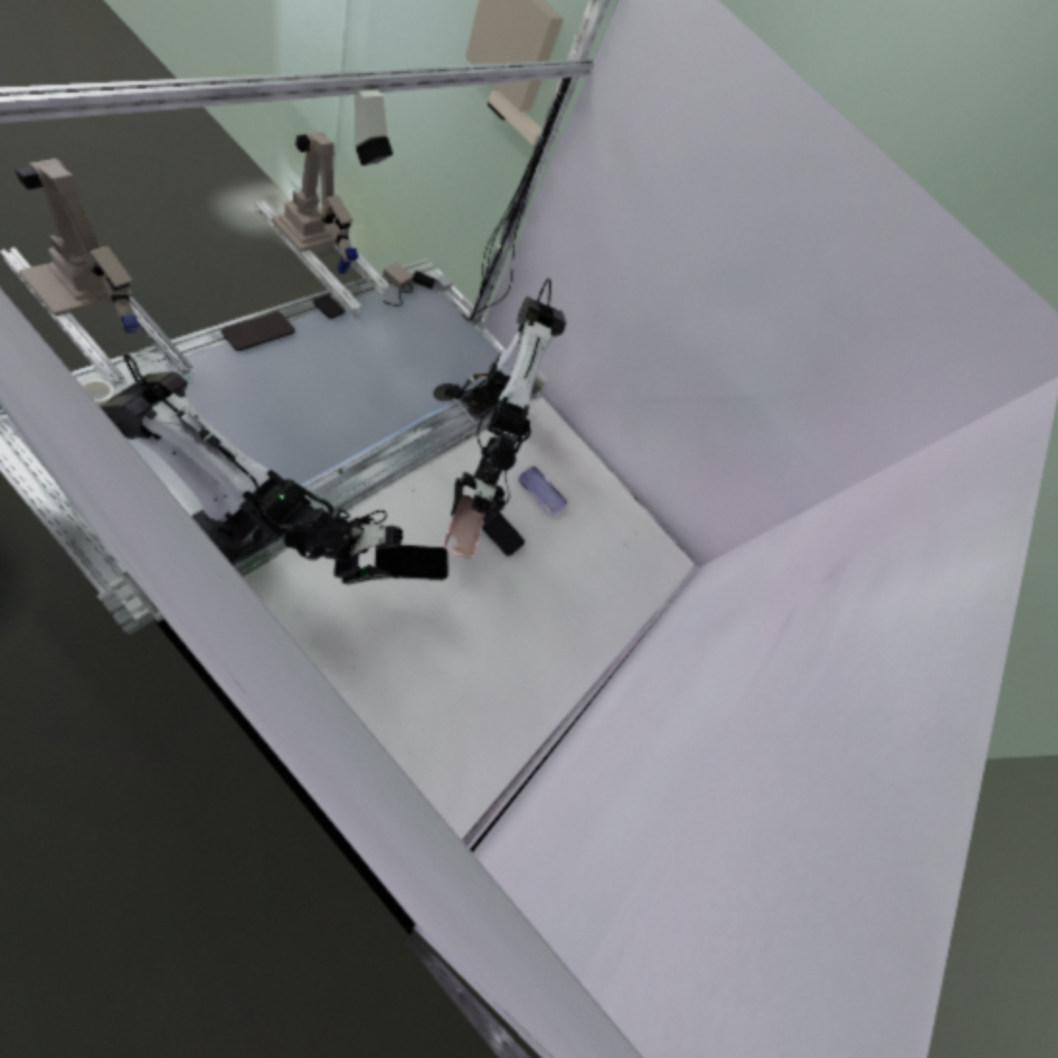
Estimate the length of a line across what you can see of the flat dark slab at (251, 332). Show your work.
True size ≈ 16.5 cm
Edge pixels: (227, 340), (288, 321)
Size in the image = sqrt((288 - 227)^2 + (340 - 321)^2) = 64 px
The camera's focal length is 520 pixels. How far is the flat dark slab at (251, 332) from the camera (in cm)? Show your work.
Depth = focal length * true size / size in the image = 520 * 16.5 / 64 = 134.1 cm
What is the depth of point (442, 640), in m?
1.199
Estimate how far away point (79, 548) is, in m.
1.005
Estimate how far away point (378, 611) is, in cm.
117.5
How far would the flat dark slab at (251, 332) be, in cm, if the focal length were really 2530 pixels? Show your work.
Depth = focal length * true size / size in the image = 2530 * 16.5 / 64 = 652.3 cm
